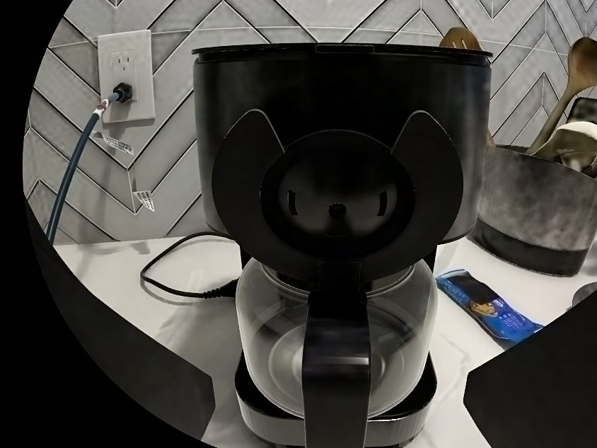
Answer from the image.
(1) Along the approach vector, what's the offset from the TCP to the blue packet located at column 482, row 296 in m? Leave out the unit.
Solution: 0.266
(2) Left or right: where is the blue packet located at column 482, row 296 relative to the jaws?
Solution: right
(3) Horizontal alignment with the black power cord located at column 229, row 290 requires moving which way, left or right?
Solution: left
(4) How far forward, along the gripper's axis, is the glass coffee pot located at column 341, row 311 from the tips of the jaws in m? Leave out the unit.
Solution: 0.062
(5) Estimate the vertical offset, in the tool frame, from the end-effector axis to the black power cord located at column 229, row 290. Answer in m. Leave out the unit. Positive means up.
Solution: -0.066
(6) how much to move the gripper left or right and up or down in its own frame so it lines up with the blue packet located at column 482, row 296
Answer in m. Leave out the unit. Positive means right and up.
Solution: (0.167, -0.073)
